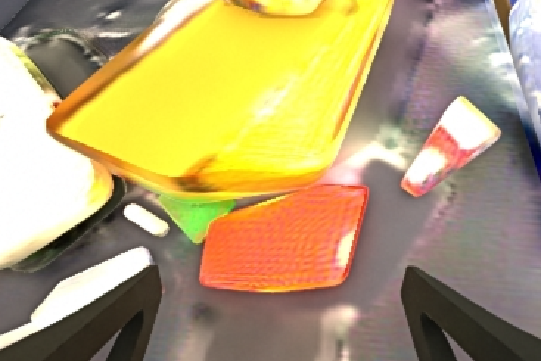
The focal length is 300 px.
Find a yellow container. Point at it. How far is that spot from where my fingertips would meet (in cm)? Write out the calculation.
Where the fingertips would meet: at (279, 280), depth ≈ 10.8 cm
Yellow container: at (182, 124), depth ≈ 15.2 cm
Forward = object depth - fingertip depth = 15.2 - 10.8 = 4.4 cm
Right of the fingertips ≈ -5.0 cm
Down from the fingertips ≈ -6.2 cm
Straight-line distance = √(forward² + right² + down²) = √(4.4² + (-5.0)² + (-6.2)²) = 9.1 cm
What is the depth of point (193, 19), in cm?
18.6
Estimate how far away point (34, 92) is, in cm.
17.8
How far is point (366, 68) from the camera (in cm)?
17.2
